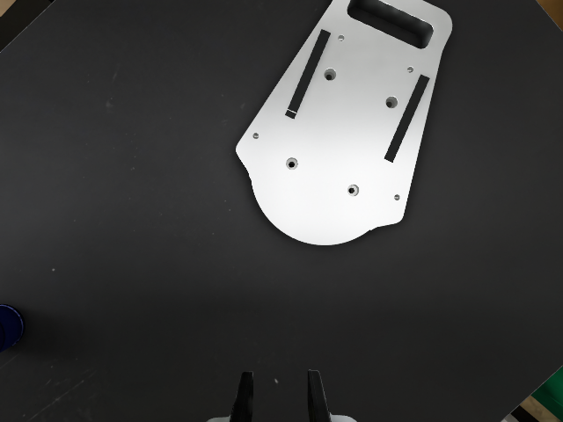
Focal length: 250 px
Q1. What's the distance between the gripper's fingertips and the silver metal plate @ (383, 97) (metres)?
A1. Approximately 0.270 m.

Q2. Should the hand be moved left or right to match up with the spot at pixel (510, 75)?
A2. Right, judging by the image.

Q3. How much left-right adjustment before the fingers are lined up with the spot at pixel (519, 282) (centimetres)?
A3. Estimate: 27.4 cm right.

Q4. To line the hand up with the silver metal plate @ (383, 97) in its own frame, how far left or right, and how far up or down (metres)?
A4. Go 0.106 m right and 0.213 m up.

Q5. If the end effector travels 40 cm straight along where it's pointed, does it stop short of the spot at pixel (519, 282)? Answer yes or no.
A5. No.

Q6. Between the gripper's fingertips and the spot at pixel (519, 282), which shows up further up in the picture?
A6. The spot at pixel (519, 282) is further up in the picture.

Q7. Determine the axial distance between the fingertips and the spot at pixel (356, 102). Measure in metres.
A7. 0.126 m in the pointing direction.

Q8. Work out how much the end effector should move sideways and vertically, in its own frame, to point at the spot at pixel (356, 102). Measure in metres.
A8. You'd move 0.079 m right and 0.207 m up.

